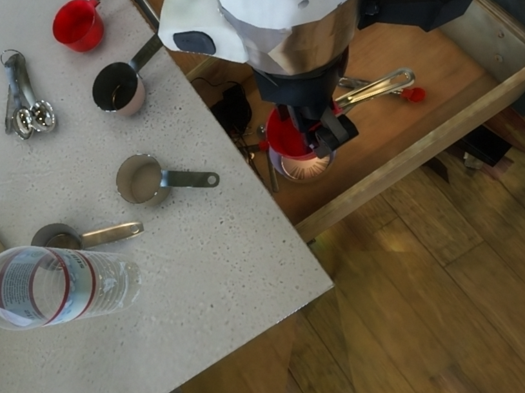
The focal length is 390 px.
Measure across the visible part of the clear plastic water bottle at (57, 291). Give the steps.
Real size ≈ 6.3 cm
Edges: (49, 247), (63, 322)
Size in the image = √((63 - 49)² + (322 - 247)²) = 76 px
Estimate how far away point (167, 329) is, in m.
0.41
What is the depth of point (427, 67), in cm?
51.8
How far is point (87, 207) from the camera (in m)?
0.47
